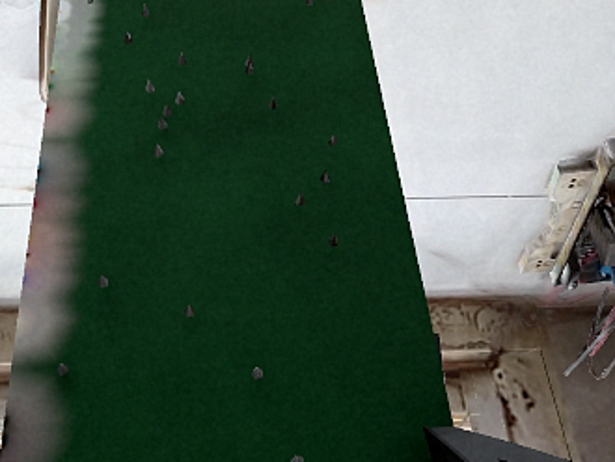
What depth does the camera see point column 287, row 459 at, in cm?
11 centimetres, roughly.
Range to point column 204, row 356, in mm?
It's roughly 120 millimetres from the lens.
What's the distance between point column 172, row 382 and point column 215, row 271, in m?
Roughly 0.02 metres in a straight line.
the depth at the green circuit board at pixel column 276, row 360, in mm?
Maybe 120 millimetres.
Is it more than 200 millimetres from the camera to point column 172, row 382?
no
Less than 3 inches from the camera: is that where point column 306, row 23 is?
no
